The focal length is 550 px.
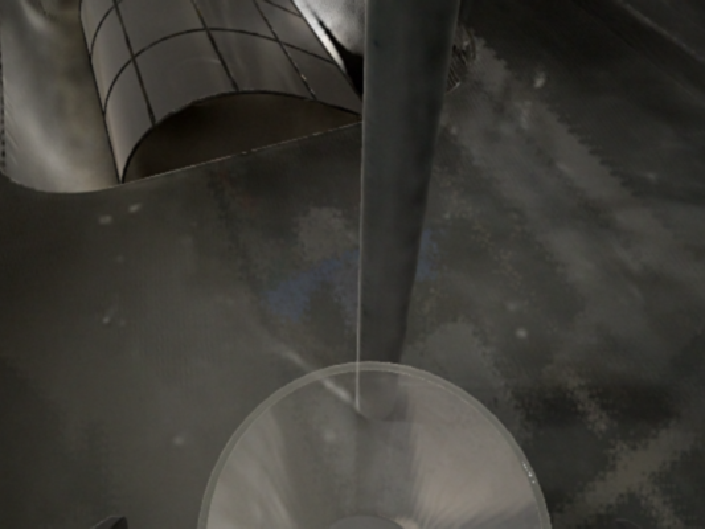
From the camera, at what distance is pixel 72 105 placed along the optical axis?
1.696 ft

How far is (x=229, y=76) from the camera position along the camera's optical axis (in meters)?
0.440

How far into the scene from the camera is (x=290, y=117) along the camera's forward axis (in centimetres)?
52.6

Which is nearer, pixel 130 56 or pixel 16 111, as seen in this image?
pixel 16 111

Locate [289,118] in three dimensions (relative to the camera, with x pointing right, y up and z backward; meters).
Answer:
(-0.060, 0.139, -0.525)

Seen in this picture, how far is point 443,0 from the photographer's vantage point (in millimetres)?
85

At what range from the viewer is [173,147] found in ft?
1.637

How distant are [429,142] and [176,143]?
1.444 ft

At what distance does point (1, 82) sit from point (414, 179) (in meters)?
0.385

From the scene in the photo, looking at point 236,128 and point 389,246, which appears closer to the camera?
point 389,246

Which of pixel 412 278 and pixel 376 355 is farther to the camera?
pixel 376 355

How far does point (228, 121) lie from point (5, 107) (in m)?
0.190

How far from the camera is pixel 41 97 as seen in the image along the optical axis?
1.581ft

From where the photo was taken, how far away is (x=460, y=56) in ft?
1.367

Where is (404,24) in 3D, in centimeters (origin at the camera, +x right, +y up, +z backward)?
(0.8, 3.8, -8.7)

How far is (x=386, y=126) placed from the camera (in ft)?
0.341

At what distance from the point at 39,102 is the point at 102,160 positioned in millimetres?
68

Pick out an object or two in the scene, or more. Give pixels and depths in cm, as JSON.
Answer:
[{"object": "steel sink", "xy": [39, 123], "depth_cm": 44.4}]
